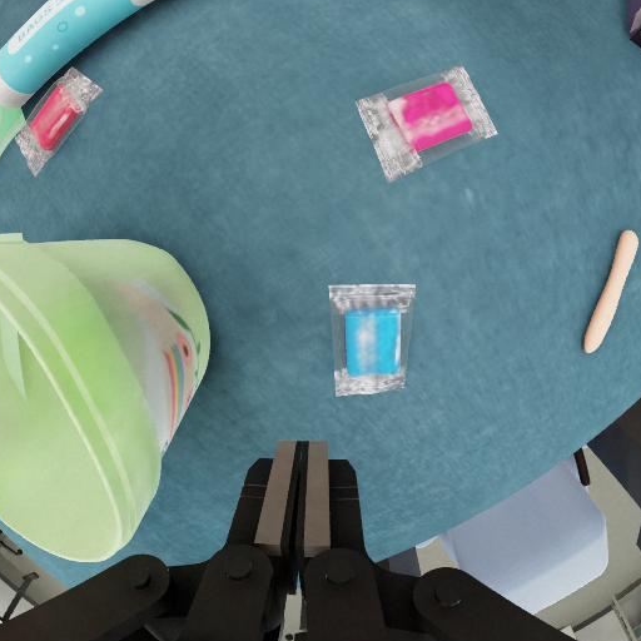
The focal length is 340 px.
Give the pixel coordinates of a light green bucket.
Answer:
(38,431)

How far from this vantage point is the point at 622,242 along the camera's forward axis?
15.7 centimetres

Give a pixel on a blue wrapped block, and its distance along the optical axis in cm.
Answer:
(379, 328), 17.8 cm

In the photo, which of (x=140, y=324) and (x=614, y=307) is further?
(x=614, y=307)

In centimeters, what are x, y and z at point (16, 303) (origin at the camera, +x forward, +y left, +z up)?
(6.6, 8.1, 0.6)

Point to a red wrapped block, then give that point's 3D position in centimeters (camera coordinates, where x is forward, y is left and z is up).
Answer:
(61, 100), at (14.0, 16.2, 14.1)

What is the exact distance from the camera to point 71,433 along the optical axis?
6.57 inches

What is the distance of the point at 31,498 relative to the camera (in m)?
0.118

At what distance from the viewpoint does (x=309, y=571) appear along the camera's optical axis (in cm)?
4.7

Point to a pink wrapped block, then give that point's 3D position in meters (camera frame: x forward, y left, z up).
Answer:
[415, 109], at (0.143, -0.046, 0.105)

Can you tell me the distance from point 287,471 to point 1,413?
0.188 meters

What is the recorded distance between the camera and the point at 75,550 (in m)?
0.100

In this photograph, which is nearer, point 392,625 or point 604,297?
point 392,625

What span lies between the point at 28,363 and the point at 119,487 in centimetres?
14.9

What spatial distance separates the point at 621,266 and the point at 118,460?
27.7 centimetres

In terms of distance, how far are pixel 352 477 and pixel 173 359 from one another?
0.094 metres

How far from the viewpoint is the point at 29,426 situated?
5.73 inches

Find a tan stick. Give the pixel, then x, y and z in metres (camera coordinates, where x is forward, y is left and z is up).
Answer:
[629, 253], at (0.155, -0.200, 0.047)

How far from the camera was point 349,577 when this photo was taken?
45 mm

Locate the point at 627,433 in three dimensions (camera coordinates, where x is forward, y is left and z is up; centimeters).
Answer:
(29.2, -39.3, -13.9)

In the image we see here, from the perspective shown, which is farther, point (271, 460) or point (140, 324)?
point (140, 324)

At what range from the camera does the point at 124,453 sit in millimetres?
84
